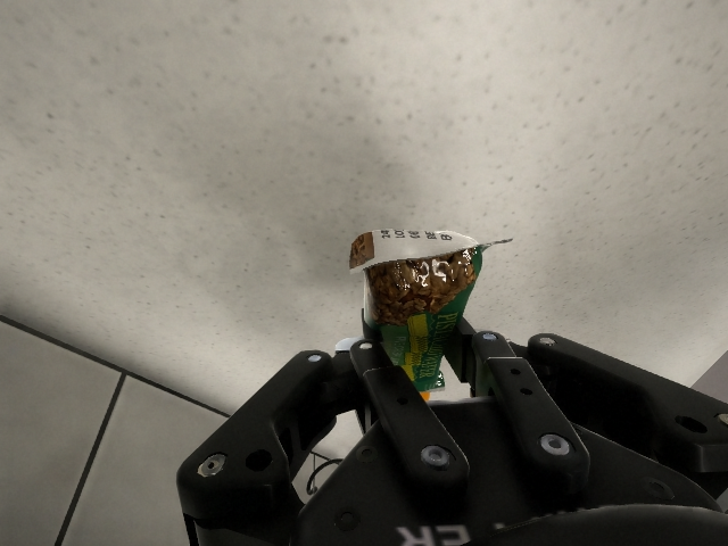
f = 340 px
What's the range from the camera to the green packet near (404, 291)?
122 mm or so.
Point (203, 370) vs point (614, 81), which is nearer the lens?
Point (614, 81) is closest.
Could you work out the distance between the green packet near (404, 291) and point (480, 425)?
Close to 50 mm.
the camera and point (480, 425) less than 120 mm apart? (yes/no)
Yes.
